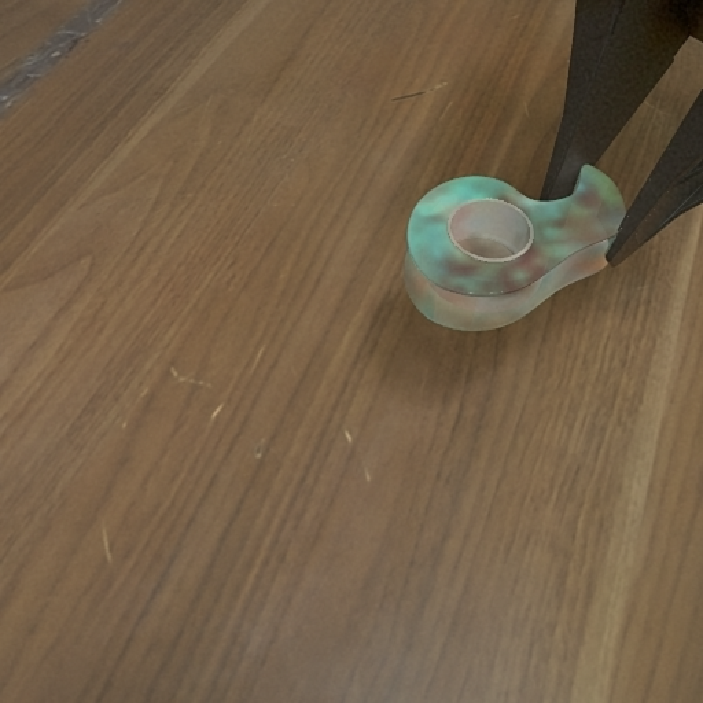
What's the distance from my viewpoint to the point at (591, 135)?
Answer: 24.9 cm.
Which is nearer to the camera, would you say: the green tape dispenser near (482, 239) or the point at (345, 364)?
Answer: The green tape dispenser near (482, 239).
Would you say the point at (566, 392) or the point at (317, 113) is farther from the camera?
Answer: The point at (317, 113).
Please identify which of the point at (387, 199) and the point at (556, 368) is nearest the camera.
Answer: The point at (556, 368).
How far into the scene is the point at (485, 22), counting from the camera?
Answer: 45.9 cm.
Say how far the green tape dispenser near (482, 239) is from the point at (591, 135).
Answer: 5.1 cm.
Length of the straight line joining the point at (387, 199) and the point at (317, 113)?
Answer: 7.4 cm.
